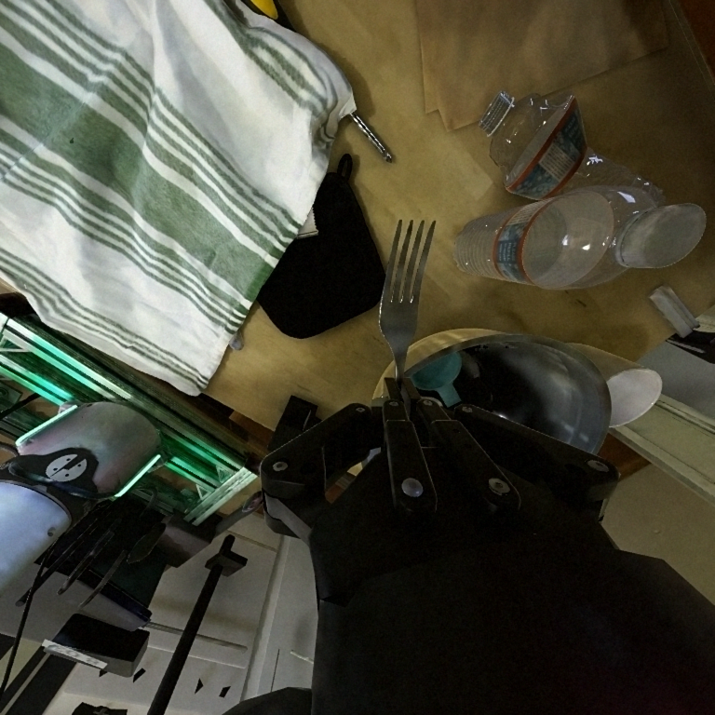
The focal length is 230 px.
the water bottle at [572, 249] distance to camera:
13.9 centimetres.
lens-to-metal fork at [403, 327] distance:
16.0 centimetres.
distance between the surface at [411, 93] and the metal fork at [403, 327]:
25.6 centimetres.
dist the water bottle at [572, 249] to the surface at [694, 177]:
31.9 centimetres.
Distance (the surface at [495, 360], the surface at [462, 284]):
12.1 centimetres.
